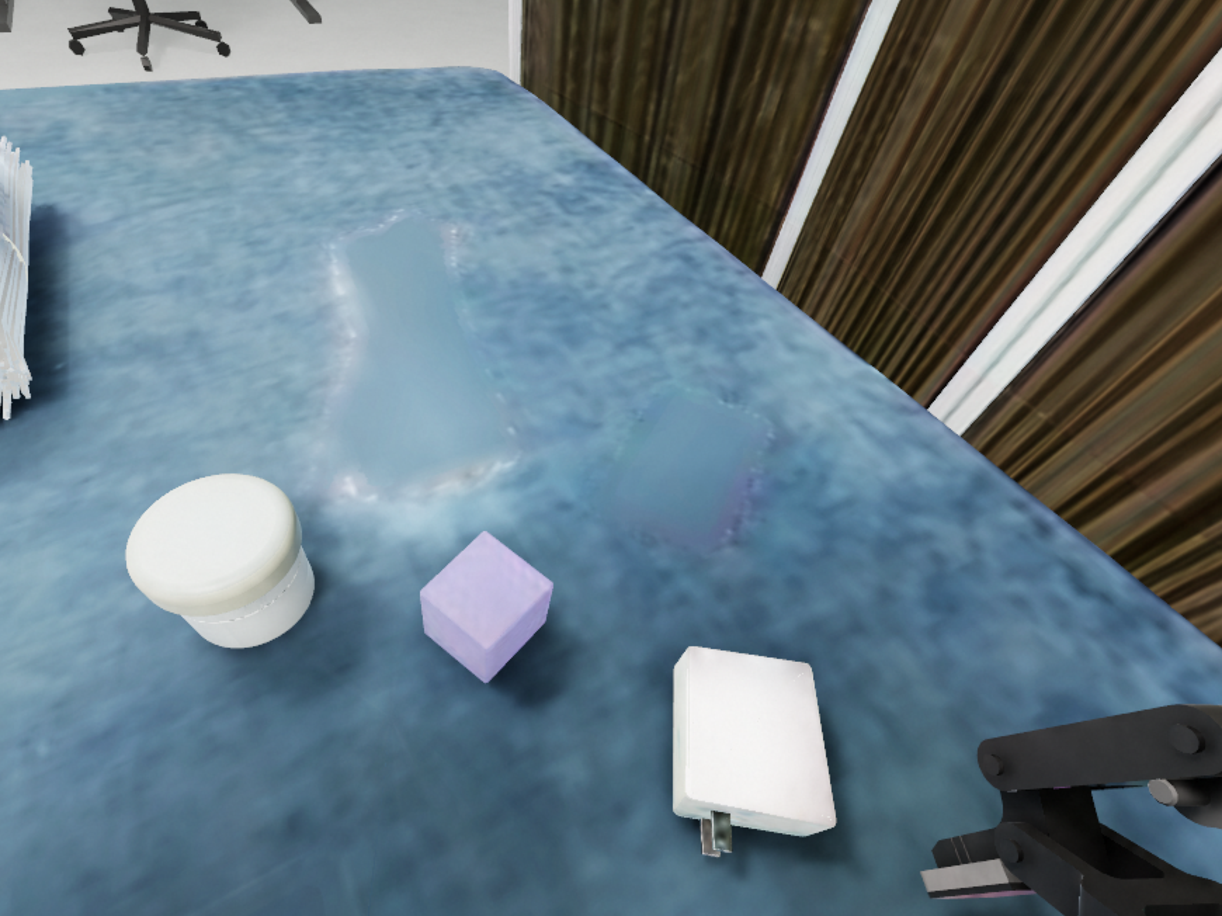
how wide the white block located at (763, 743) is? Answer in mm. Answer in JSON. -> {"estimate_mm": 52}
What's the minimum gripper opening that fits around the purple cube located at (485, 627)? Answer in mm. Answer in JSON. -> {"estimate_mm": 50}
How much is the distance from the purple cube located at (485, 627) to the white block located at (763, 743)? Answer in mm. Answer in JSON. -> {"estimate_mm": 105}
